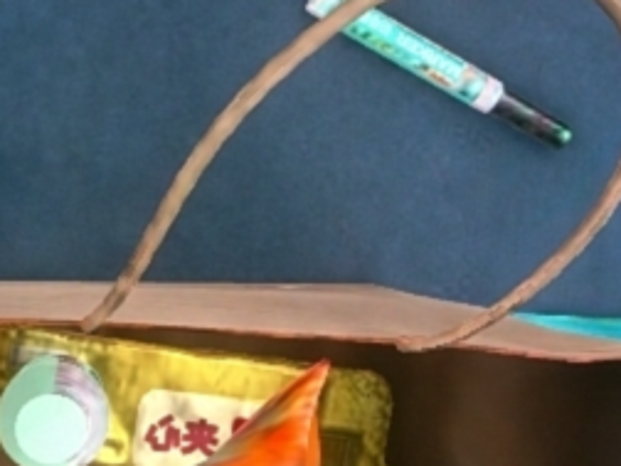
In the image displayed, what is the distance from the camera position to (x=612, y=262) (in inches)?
20.96

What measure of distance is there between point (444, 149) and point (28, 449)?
27.0 centimetres

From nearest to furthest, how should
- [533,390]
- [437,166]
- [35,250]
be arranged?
[533,390] < [35,250] < [437,166]

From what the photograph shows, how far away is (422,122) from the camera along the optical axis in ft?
1.680

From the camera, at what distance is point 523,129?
51.2 centimetres

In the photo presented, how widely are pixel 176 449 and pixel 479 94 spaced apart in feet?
0.709

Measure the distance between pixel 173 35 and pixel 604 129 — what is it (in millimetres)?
216

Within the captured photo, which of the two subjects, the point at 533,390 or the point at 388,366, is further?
the point at 388,366

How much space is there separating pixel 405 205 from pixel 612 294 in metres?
0.115

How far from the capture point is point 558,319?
0.517 metres

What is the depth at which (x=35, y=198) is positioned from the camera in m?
0.473

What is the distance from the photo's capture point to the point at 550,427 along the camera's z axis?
0.962ft

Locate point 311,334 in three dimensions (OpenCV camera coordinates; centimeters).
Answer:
(0.0, 2.2, 23.0)

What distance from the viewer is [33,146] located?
1.551ft

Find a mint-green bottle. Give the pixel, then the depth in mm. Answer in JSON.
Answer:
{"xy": [20, 385], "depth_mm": 335}

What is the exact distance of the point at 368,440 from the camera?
1.498 ft

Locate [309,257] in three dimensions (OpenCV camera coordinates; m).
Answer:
(-0.001, 0.012, 0.499)

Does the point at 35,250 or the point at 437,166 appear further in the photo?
the point at 437,166
